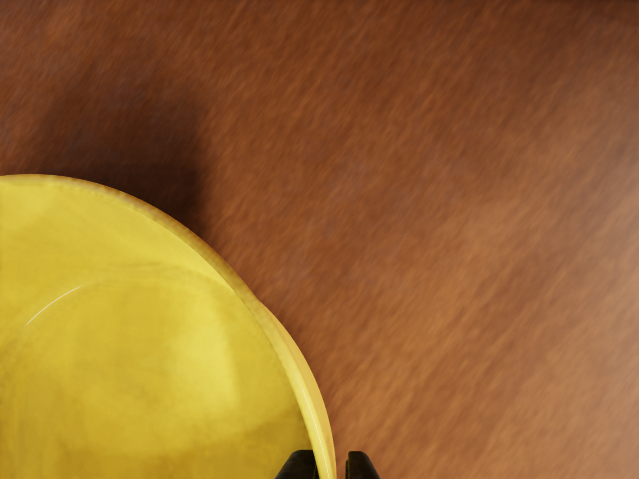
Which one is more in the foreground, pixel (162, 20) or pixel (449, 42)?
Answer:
Pixel (449, 42)
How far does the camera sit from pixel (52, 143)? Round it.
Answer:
17 centimeters
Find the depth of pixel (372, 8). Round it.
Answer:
15 centimeters
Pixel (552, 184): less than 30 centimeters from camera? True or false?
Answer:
True
